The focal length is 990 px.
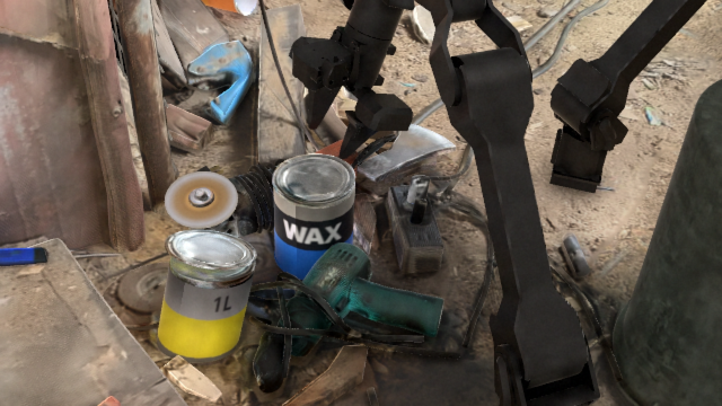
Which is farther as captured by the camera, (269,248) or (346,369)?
(269,248)

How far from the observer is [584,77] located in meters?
1.231

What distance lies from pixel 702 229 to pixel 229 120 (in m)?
0.713

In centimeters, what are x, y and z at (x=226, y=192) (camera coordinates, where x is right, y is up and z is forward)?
(-16.0, 1.3, 117.5)

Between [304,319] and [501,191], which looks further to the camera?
[304,319]

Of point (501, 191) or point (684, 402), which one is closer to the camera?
point (501, 191)

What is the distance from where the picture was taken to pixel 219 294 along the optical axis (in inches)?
40.30

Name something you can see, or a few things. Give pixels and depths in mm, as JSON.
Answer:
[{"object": "brown wood offcut", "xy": [323, 390], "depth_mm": 1025}, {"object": "dark rectangular block", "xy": [421, 253], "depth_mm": 1171}, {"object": "green power drill", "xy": [406, 311], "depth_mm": 1090}]

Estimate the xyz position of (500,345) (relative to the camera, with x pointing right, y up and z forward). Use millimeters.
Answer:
(131, -134, 926)

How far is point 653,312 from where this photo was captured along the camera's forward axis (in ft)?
3.398

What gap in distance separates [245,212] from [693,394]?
542mm

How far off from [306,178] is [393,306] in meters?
0.178

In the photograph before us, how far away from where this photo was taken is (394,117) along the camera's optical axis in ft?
3.689

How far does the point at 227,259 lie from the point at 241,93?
0.469m

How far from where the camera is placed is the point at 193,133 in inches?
53.86

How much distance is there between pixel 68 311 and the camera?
39.88 inches

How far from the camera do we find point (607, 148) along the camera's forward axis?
1259mm

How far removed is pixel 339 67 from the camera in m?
1.100
